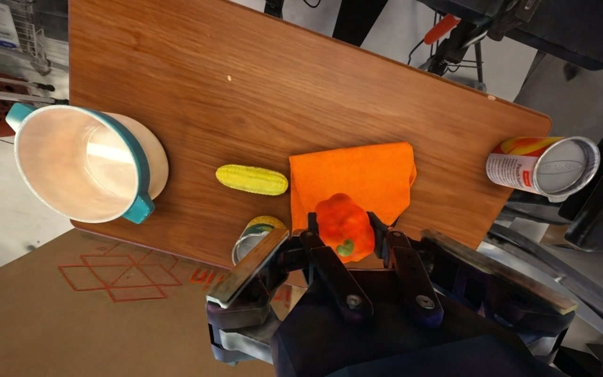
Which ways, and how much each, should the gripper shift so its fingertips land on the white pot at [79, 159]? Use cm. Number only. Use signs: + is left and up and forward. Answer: +32.7, +4.3, +9.1
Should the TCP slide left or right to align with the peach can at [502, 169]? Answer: right
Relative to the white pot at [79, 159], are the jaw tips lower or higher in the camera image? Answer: lower
